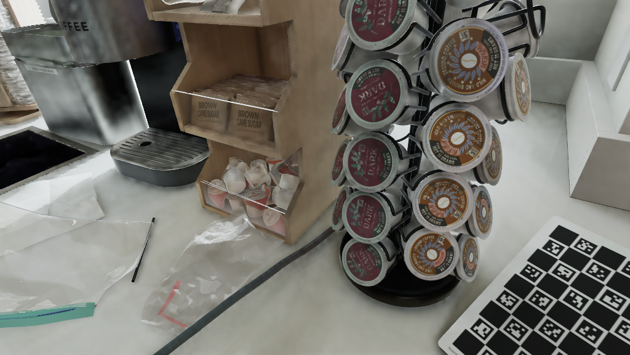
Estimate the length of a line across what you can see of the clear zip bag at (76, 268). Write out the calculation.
Actual span ≈ 11.4 cm
Endpoints: (76, 218), (76, 318)
Apparent span = 318 − 218 = 100 px
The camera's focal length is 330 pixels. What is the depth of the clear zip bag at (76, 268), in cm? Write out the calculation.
Depth = focal length × actual span ÷ apparent span = 330 × 11.4 ÷ 100 = 37.6 cm
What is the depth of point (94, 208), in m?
0.507
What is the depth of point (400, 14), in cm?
20.9
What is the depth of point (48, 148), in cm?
79.2
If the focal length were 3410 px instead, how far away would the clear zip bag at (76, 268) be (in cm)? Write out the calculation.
Depth = focal length × actual span ÷ apparent span = 3410 × 11.4 ÷ 100 = 388.7 cm
